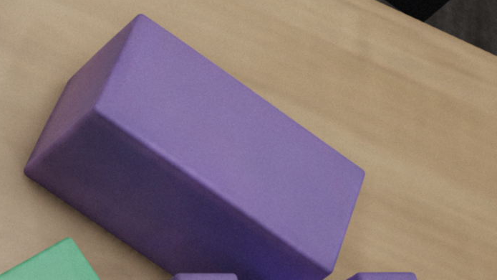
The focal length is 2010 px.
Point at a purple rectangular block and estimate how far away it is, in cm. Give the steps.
Pixel: (187, 177)
Endpoints: (66, 82), (334, 265)
Size in the image = sqrt((334 - 66)^2 + (265 - 82)^2) = 325 px
Physical size: about 8.6 cm
Depth = focal length * physical size / size in the image = 2010 * 8.6 / 325 = 53.2 cm
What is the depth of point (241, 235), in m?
0.516
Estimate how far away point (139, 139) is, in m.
0.504
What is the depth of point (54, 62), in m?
0.554
